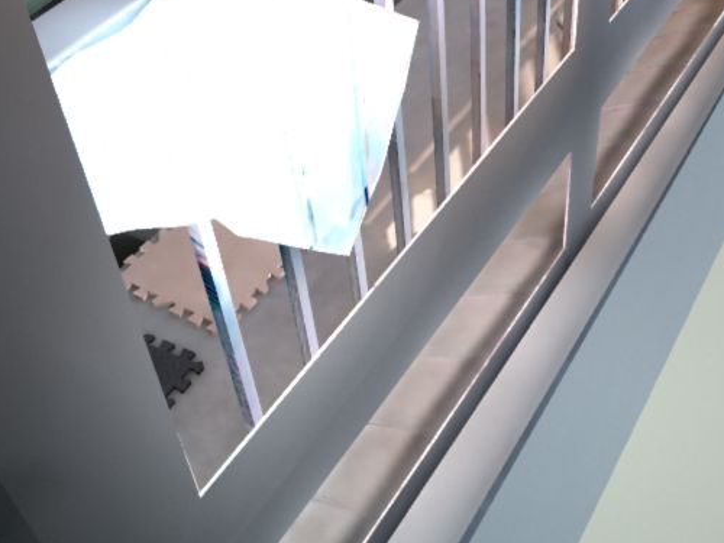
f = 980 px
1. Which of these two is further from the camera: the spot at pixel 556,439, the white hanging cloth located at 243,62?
The spot at pixel 556,439.
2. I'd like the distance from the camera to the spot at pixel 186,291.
1.895 metres.
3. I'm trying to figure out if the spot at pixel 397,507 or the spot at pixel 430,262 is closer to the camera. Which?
The spot at pixel 430,262.
